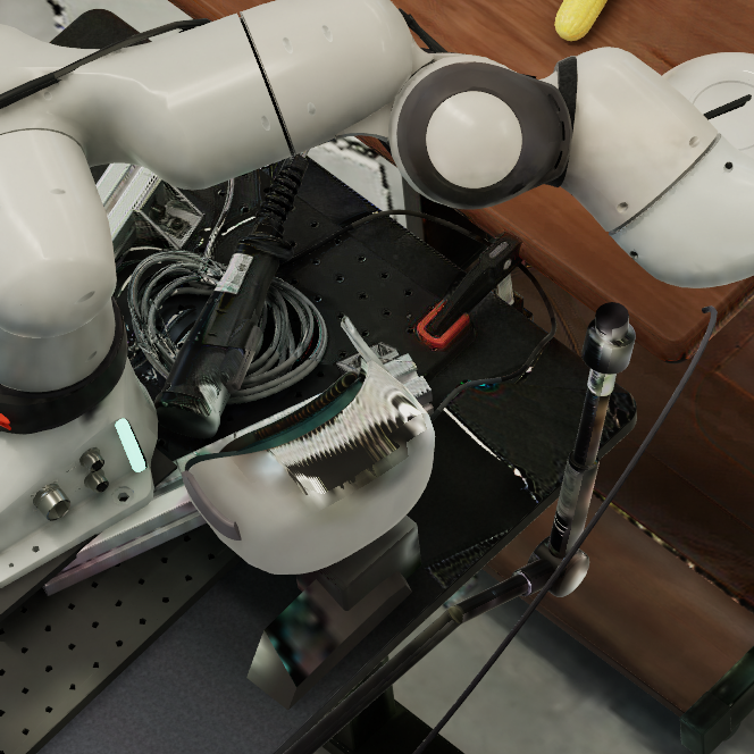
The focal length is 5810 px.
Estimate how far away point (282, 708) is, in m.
4.371
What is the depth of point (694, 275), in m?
4.189
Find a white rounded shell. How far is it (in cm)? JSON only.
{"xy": [316, 491], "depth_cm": 428.4}
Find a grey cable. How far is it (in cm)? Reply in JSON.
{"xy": [161, 285], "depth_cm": 455.6}
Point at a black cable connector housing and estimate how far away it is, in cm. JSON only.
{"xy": [208, 383], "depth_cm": 445.2}
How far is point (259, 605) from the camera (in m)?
4.420
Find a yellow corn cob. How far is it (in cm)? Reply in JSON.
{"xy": [574, 21], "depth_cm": 462.7}
